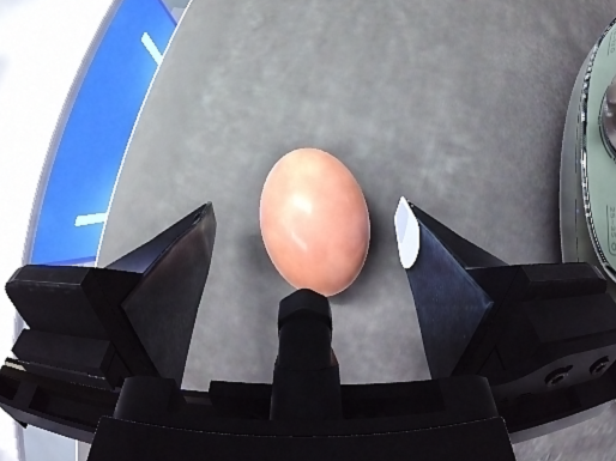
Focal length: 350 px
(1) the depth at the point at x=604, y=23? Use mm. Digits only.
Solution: 152
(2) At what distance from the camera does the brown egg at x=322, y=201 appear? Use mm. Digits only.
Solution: 116
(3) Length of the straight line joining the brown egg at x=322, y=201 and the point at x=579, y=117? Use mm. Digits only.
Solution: 123
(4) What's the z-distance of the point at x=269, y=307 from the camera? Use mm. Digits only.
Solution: 158
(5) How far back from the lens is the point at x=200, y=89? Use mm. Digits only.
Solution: 157
